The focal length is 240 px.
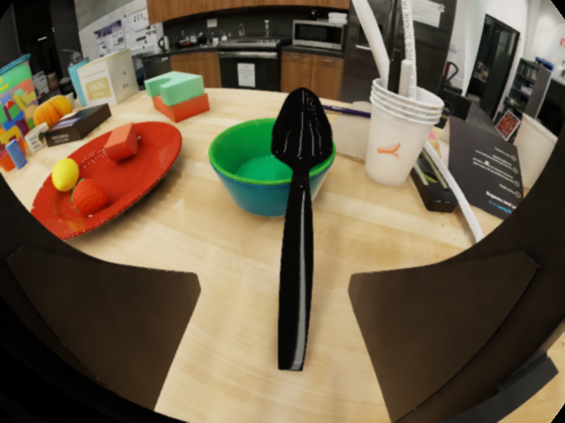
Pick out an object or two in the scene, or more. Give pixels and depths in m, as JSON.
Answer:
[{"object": "black spoon", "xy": [297, 141], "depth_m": 0.208}, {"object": "white paper cup", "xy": [403, 139], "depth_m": 0.208}, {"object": "white baking box", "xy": [116, 78], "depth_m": 0.483}, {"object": "green arch block", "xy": [182, 88], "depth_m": 0.350}, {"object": "black box", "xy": [76, 127], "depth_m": 0.351}]

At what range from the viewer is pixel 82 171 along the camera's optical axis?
284 mm

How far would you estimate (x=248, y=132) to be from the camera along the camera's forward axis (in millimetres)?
251

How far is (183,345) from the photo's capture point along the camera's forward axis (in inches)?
5.46

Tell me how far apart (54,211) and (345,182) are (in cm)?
37.9

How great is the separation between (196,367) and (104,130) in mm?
519

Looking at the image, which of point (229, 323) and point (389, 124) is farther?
point (389, 124)

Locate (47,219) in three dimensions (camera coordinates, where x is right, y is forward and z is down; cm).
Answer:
(-29.6, 19.1, 1.1)

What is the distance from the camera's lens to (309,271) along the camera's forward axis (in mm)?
150

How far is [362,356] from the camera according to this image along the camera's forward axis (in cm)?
13.5

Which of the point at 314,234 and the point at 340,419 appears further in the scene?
the point at 314,234

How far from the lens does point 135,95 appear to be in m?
0.569

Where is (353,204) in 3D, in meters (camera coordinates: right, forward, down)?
(0.074, 0.237, -0.008)

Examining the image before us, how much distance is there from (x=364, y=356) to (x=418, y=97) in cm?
27.0

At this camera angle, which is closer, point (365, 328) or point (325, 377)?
point (365, 328)

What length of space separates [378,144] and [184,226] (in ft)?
0.710

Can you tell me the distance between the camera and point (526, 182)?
0.856ft

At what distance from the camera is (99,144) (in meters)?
0.311
